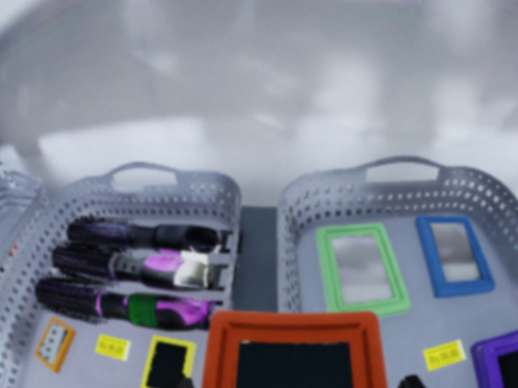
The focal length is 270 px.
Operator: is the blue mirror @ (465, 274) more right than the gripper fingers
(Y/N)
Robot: Y
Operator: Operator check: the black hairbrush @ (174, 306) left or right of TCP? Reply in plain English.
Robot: Relative to the gripper, the black hairbrush @ (174, 306) is on the left.
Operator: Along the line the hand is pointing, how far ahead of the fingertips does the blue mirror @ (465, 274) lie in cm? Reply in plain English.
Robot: For the fingertips to be even with the blue mirror @ (465, 274), the arm must advance 14 cm.
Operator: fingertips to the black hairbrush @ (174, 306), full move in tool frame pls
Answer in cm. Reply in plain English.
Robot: The TCP reaches the black hairbrush @ (174, 306) after a tool-frame translation of 10 cm to the left, 2 cm down and 10 cm forward.
